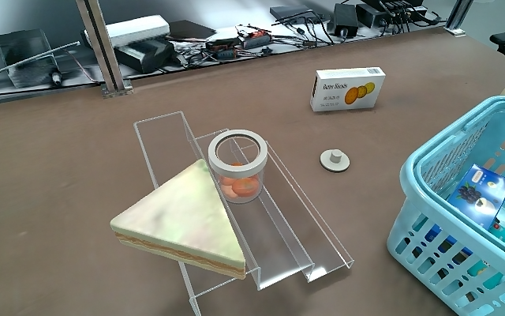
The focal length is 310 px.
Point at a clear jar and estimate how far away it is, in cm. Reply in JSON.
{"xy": [233, 181], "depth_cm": 40.4}
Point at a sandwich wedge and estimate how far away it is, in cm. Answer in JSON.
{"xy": [193, 238], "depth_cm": 29.7}
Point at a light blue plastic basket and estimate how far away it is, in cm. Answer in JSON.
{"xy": [466, 235], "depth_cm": 33.1}
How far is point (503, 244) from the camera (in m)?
0.318
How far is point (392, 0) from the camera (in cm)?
105.5
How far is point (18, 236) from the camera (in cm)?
50.7
